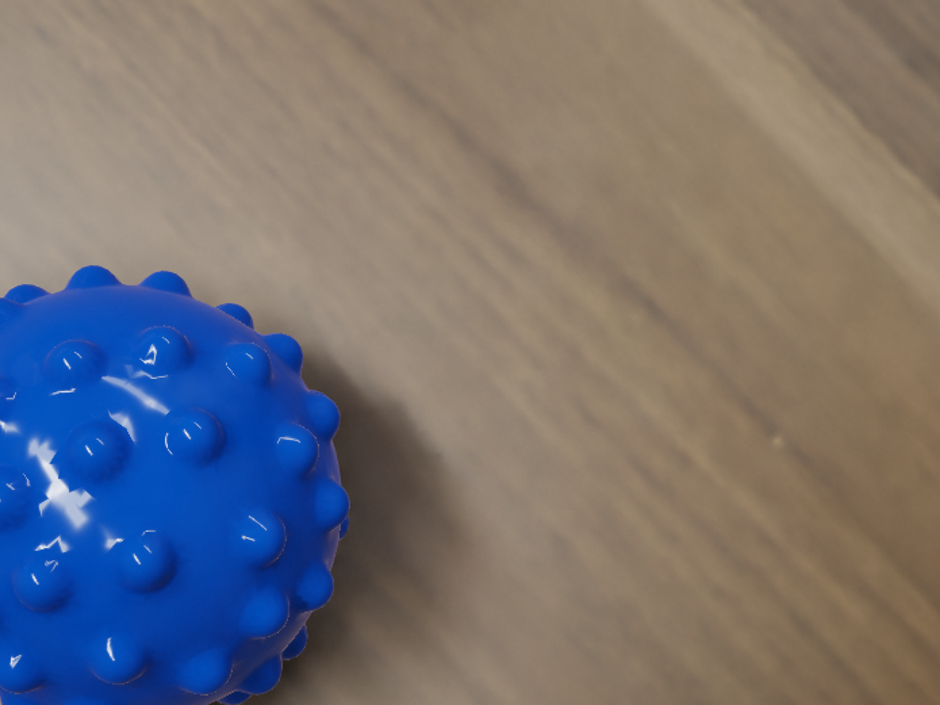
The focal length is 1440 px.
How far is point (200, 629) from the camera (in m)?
0.173
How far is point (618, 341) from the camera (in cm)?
22.8
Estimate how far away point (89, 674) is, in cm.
17.2
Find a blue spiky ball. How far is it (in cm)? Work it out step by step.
Pixel: (72, 533)
Endpoints: (0, 696), (227, 303)
Apparent span = sqrt((227 - 0)^2 + (696 - 303)^2) = 454 px
Real span ≈ 5.7 cm
Distance from the camera = focal length * real span / apparent span = 1440 * 5.7 / 454 = 18.1 cm
